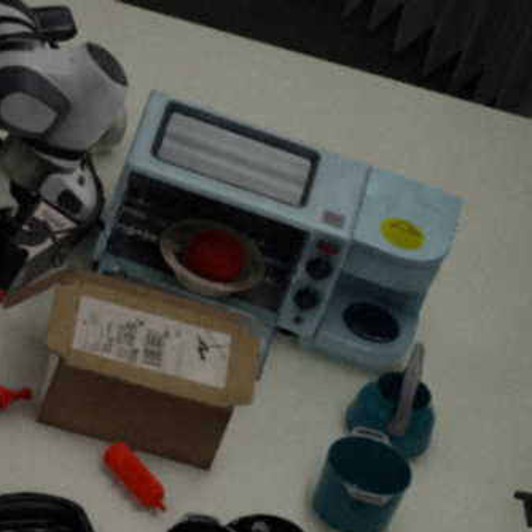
What's the teal pot at column 379, row 485's width? [m] Leave out the unit.
Answer:
0.11
If you stretched a string from the brown cardboard box at column 99, row 344 straight to the red squeeze bottle at column 147, row 486, how long would it be? [m] Leave out the unit.
Answer:
0.20
